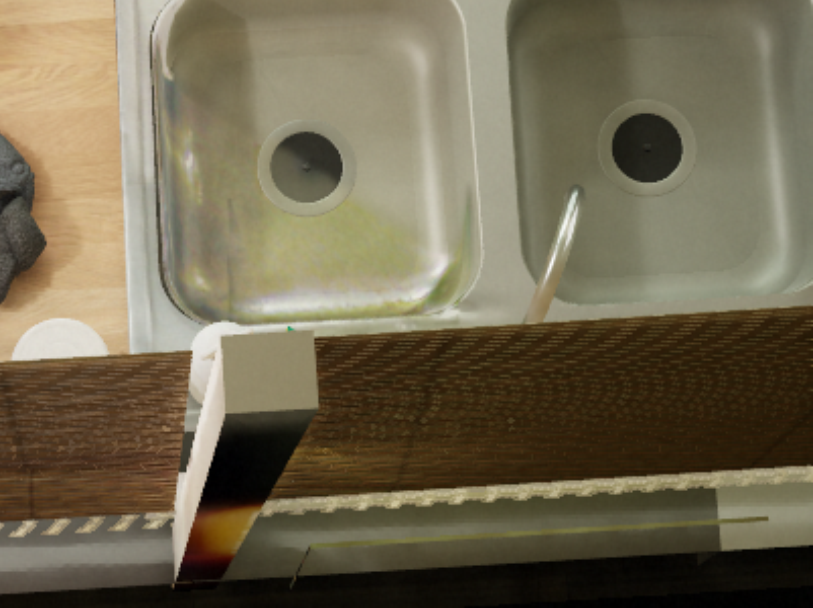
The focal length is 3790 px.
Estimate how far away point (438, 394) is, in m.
3.254
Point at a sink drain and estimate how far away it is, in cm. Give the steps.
Pixel: (307, 165)
Edges: (269, 167), (342, 167)
Size in pixels = 342 - 269 = 73 px
Actual size ≈ 8.4 cm
Depth = focal length * actual size / size in pixels = 3790 * 8.4 / 73 = 436.1 cm
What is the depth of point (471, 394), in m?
3.273
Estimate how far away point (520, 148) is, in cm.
437.0
